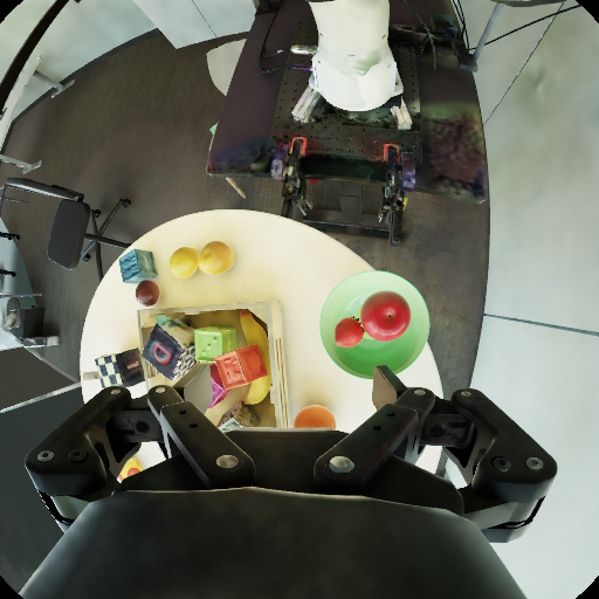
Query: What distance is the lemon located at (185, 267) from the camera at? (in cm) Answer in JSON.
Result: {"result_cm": 47.2}
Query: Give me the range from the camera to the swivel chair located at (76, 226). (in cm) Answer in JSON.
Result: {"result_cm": 135.8}
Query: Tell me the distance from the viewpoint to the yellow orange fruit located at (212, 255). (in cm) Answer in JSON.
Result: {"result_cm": 45.1}
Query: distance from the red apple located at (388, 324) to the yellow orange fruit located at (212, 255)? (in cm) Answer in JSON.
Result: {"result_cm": 30.1}
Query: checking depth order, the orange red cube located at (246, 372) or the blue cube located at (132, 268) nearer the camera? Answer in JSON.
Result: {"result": "orange red cube"}
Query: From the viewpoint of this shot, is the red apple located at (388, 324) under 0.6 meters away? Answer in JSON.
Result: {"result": true}
